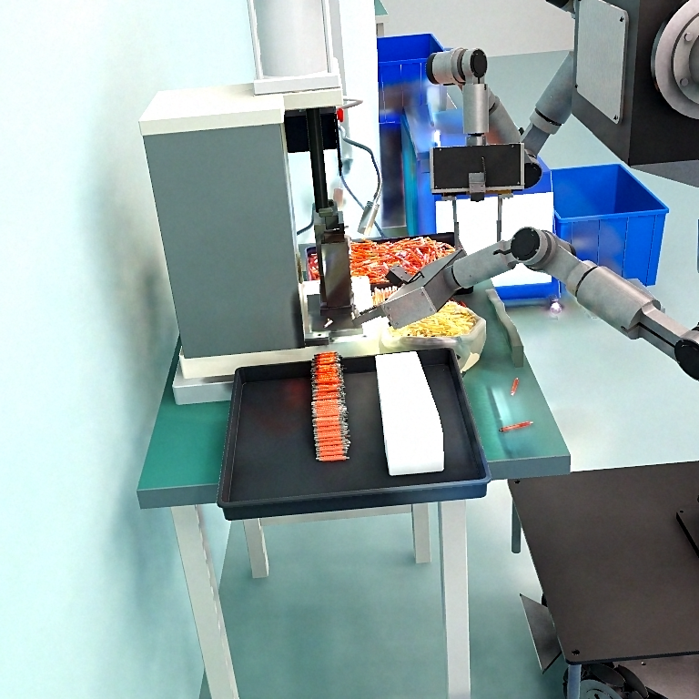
Q1. Is the long white block at (x=410, y=423) more than 0.2 m wide, edge to edge? True or false?
A1. False.

Q2. how far away is the long white block at (x=410, y=423) from the crimping machine at (x=244, y=153)
In m, please. No need to be exact.
A2. ~0.4 m.

